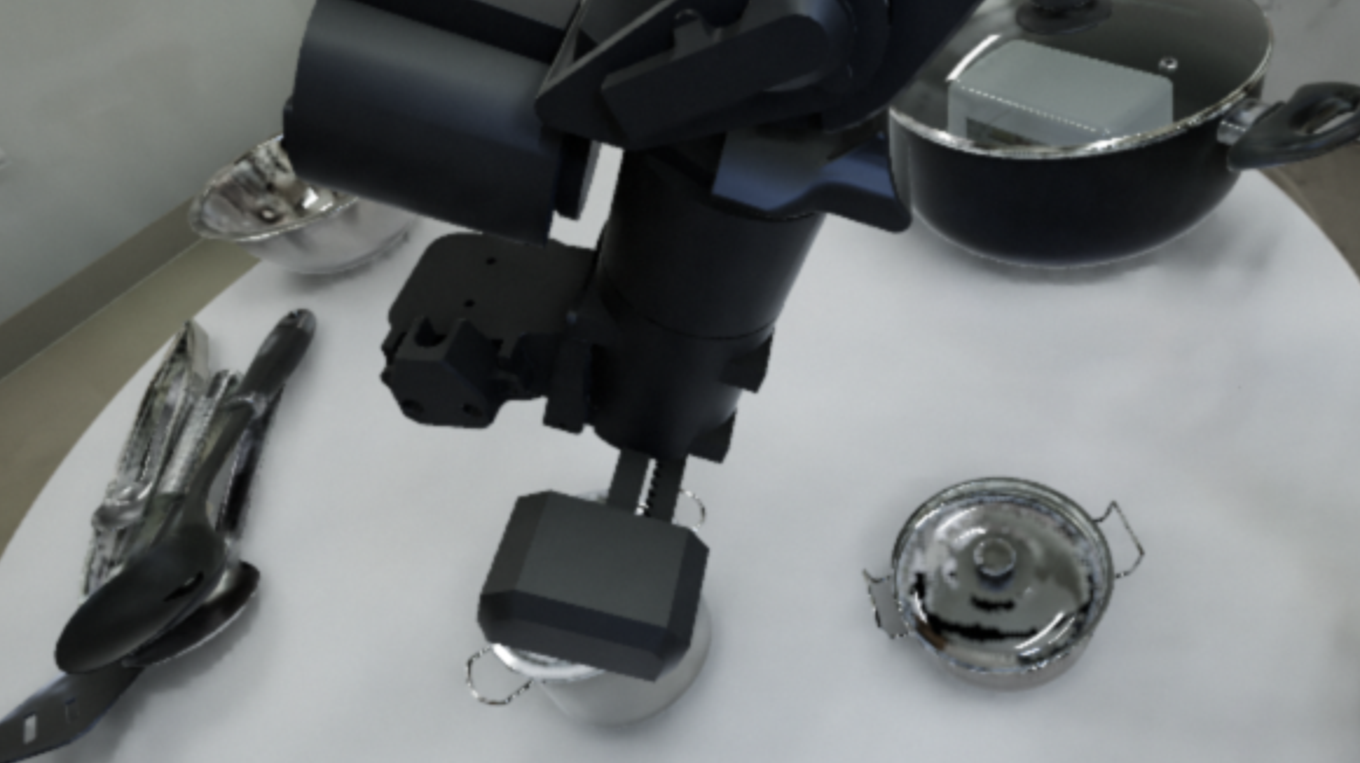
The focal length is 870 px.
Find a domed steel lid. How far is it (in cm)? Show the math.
Location: (1019, 590)
Endpoints: (927, 512), (1062, 648)
Apparent size = √((1062 - 927)² + (648 - 512)²) = 192 px
Real size ≈ 9.0 cm
Depth = focal length · real size / apparent size = 870 · 9.0 / 192 = 40.8 cm
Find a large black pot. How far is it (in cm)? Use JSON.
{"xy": [970, 211], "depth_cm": 55.9}
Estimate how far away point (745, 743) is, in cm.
40.8
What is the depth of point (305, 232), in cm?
69.4
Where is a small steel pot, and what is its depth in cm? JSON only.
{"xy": [960, 490], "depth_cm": 43.7}
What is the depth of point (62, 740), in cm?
43.1
